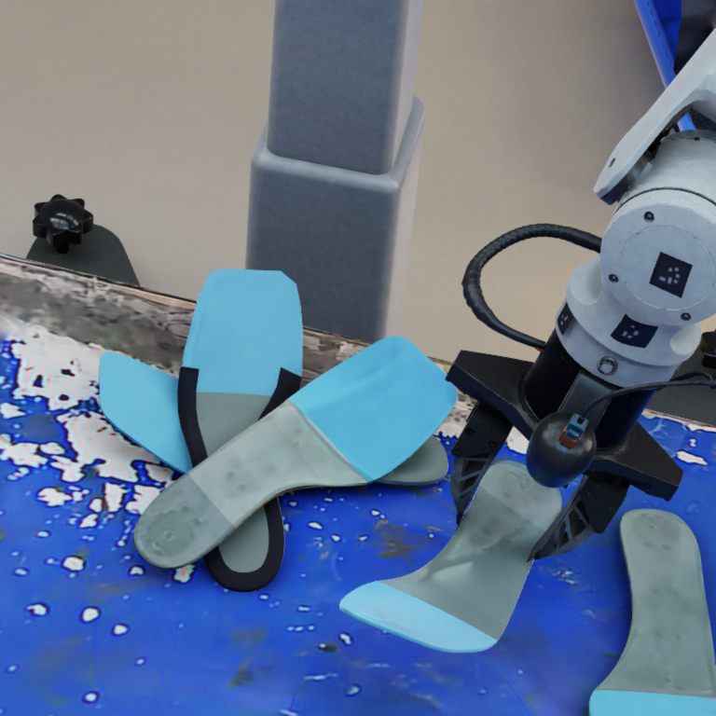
The nearer to the camera, of the spot at (468, 334) and the spot at (392, 484), is the spot at (392, 484).
Between the spot at (260, 25) and the spot at (346, 363), the lens is nearest to the spot at (346, 363).
Seen from the camera, of the spot at (8, 97) and the spot at (54, 612) the further one is the spot at (8, 97).
Measured from the camera, the spot at (116, 477) is 5.6 ft away.
As the crow flies, the spot at (54, 612) to the spot at (346, 363) is 0.9 ft.
The straight-line distance between the spot at (116, 477) and the spot at (392, 484) is 0.6 ft.
